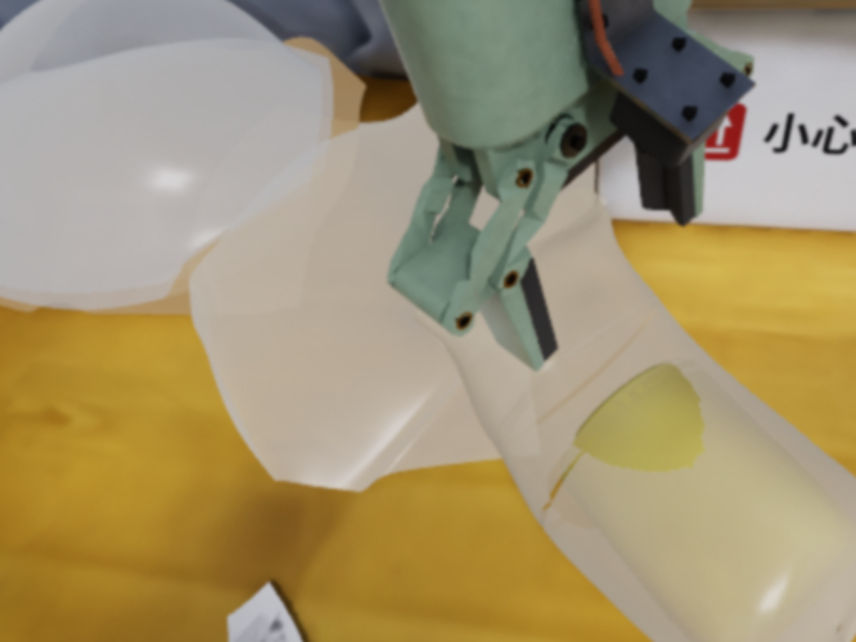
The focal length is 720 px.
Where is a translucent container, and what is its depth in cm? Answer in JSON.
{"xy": [659, 523], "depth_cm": 25.4}
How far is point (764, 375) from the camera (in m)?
0.362
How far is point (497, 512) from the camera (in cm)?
33.2
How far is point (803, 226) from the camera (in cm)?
41.8
